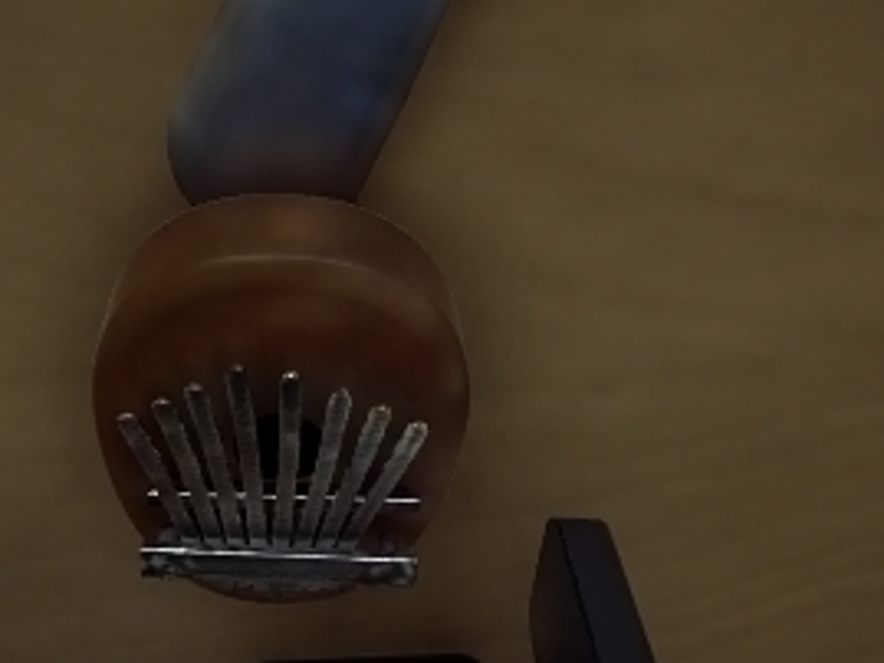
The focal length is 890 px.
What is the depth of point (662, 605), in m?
0.173
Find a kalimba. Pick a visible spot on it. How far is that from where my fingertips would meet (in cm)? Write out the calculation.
Where the fingertips would meet: at (252, 518), depth ≈ 12.0 cm
Kalimba: at (254, 339), depth ≈ 10.8 cm
Ahead = object depth − fingertip depth = 10.8 − 12.0 = -1.2 cm
Right of the fingertips ≈ 0.1 cm
Down from the fingertips ≈ -2.4 cm
Distance = √(ahead² + right² + down²) = √((-1.2)² + 0.1² + (-2.4)²) = 2.7 cm
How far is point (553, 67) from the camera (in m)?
0.107
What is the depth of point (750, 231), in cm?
12.1
